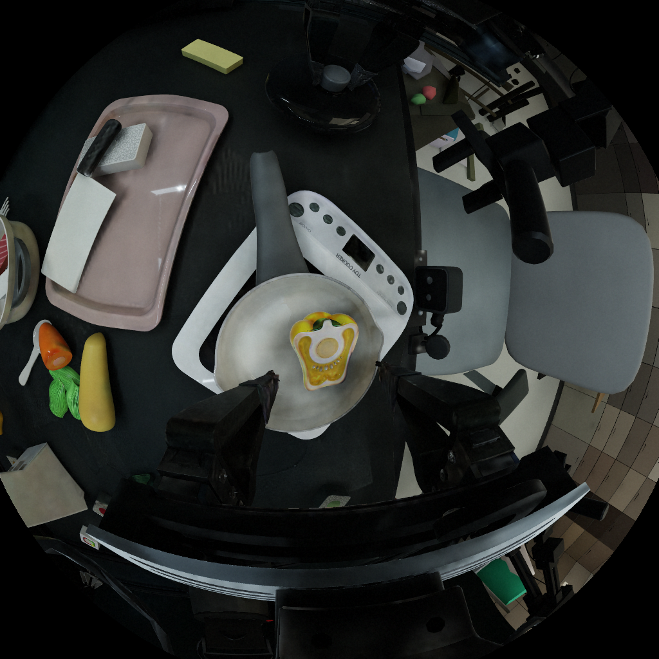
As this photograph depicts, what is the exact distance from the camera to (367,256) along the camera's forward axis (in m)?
0.203

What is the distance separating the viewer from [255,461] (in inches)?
4.07

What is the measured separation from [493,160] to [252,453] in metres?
0.243

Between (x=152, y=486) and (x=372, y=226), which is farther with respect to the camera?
(x=372, y=226)

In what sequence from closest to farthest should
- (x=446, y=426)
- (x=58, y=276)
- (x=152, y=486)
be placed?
(x=152, y=486), (x=446, y=426), (x=58, y=276)

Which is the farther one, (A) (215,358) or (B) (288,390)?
(B) (288,390)

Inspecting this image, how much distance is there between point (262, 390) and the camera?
11.6cm

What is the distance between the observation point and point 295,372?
0.635 feet

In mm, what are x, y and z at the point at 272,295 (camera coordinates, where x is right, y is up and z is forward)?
(-40, 24, 172)

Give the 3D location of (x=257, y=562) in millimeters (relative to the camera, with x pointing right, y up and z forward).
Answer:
(-109, -352, 249)

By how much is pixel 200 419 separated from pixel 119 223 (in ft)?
0.668

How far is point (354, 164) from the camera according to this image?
0.206 metres

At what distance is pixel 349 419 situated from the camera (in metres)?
0.264

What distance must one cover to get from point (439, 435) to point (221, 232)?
0.696ft

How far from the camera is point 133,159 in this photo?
125 millimetres

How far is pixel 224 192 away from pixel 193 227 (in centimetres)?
4.0

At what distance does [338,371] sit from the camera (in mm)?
188
